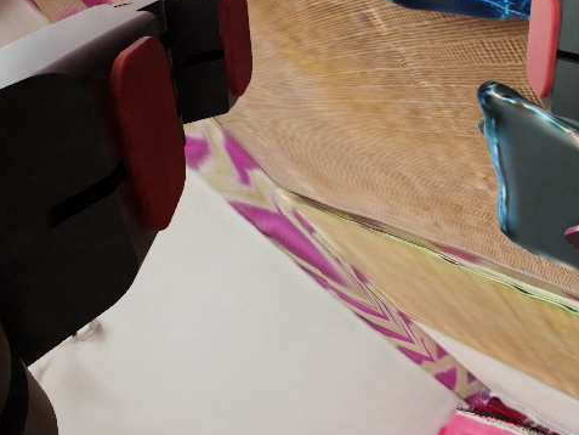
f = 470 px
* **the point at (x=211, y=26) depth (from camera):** 126 mm
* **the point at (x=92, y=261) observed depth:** 73 mm
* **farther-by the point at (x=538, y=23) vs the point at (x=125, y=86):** 53 mm
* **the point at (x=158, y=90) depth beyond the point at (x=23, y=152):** 28 mm
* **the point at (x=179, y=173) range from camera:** 98 mm
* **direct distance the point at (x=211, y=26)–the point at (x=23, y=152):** 83 mm
